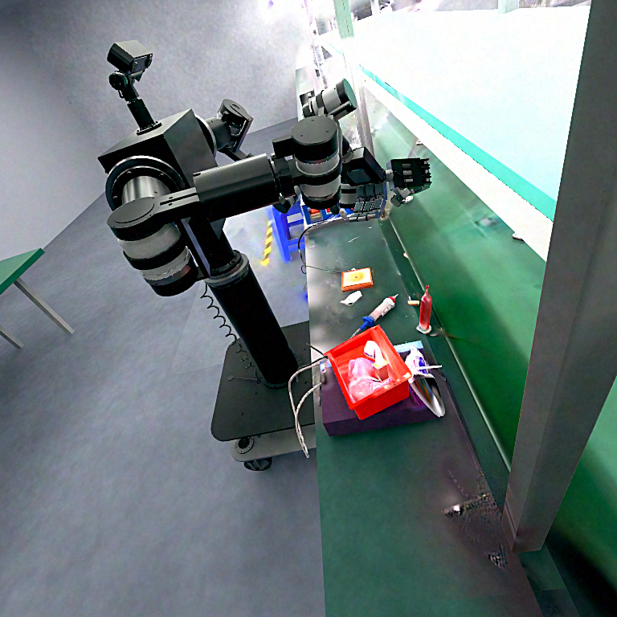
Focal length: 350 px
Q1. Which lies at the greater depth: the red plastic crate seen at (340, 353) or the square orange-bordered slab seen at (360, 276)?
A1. The square orange-bordered slab.

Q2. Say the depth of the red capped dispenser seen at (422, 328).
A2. 94.2 cm.

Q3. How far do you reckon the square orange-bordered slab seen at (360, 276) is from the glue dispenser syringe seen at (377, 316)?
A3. 21.3 cm.

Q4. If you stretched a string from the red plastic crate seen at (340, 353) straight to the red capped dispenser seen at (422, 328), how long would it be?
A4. 24.4 cm.

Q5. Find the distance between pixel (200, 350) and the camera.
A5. 240.9 cm.

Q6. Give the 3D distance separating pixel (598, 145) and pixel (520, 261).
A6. 100.7 cm.

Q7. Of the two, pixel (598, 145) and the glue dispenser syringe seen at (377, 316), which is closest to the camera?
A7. Pixel (598, 145).

